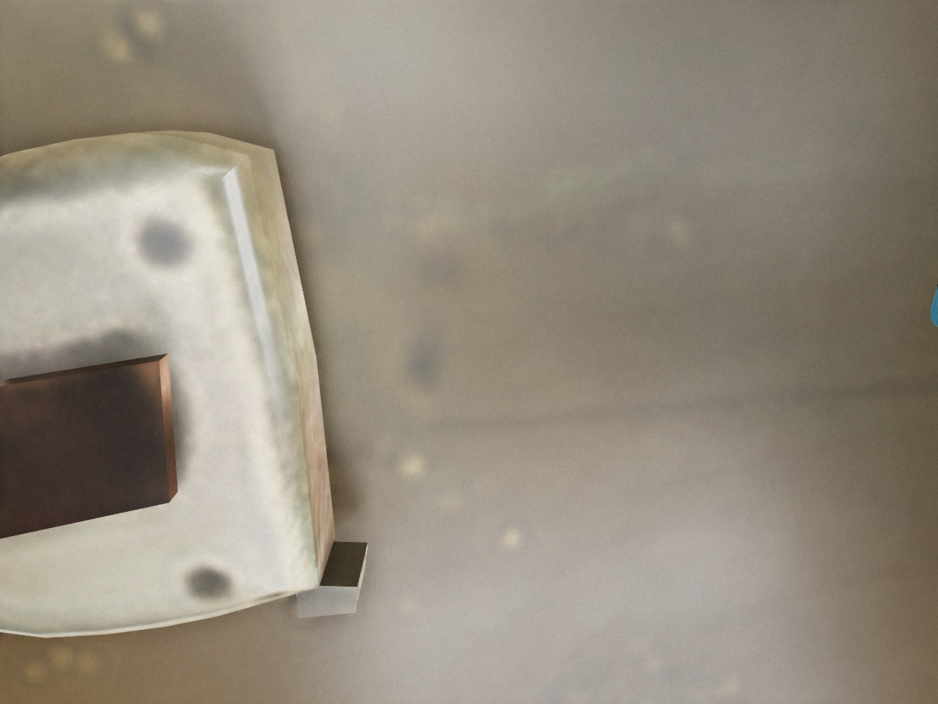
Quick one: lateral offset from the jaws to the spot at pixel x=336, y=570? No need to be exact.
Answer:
Left by 2 centimeters.
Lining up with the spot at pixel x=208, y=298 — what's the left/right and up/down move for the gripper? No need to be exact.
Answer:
Left by 3 centimeters, then down by 2 centimeters.
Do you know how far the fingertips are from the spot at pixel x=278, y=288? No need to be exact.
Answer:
4 centimeters.
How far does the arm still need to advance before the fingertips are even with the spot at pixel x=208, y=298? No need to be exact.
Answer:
2 centimeters.
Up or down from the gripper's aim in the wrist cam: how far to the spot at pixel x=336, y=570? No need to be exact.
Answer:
Down by 6 centimeters.
